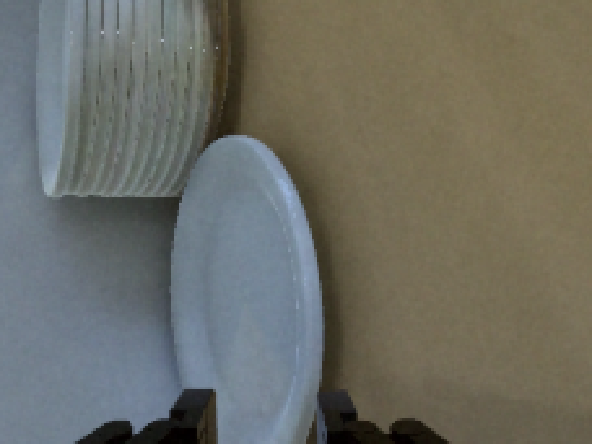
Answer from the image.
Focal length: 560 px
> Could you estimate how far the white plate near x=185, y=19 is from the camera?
12.9 in
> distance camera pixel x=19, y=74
19.3 in
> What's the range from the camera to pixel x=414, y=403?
8.8 in
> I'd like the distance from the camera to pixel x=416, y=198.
8.7 in
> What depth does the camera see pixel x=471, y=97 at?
7.7 in
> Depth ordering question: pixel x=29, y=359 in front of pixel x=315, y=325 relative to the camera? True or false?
false
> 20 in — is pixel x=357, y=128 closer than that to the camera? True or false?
true
